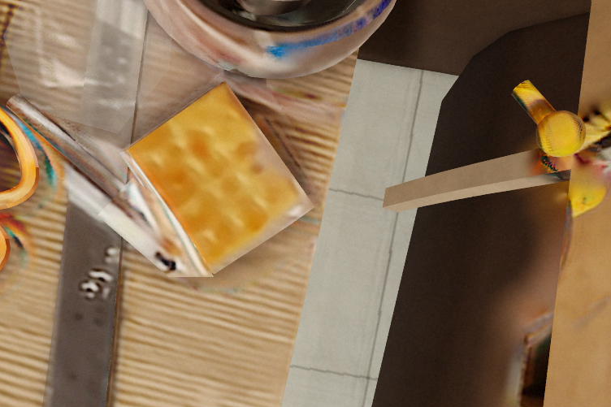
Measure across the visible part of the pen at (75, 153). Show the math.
True size: about 6.5 cm
Opposite edges: (10, 97), (119, 191)
Size in pixels = sqrt((119 - 10)^2 + (191 - 97)^2) = 144 px
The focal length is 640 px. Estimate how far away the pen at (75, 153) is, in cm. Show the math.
Depth = focal length * true size / size in pixels = 640 * 6.5 / 144 = 28.9 cm
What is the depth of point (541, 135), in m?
0.57
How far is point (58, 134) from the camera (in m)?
0.29
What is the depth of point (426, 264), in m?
1.03
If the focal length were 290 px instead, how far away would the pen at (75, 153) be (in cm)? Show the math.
Depth = focal length * true size / size in pixels = 290 * 6.5 / 144 = 13.1 cm
